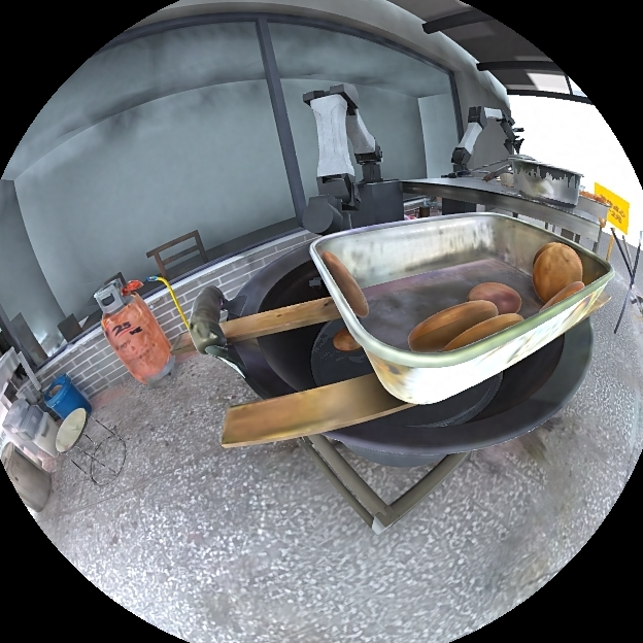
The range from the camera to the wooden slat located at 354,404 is 176 mm.
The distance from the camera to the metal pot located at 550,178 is 268 mm.
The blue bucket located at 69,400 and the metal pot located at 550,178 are 2387 mm apart.
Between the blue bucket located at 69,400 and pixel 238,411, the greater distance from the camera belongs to the blue bucket located at 69,400.
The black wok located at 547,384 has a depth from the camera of 163 mm.
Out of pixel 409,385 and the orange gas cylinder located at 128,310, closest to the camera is pixel 409,385.
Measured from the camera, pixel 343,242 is 305 mm away.
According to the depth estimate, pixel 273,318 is 300 mm from the camera.
